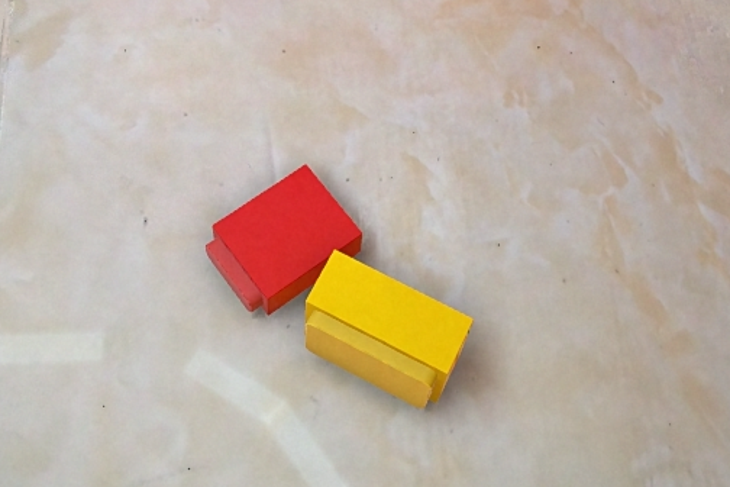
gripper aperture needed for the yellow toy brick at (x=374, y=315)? around 0.048 m
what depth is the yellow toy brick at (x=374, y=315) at around 0.362 m
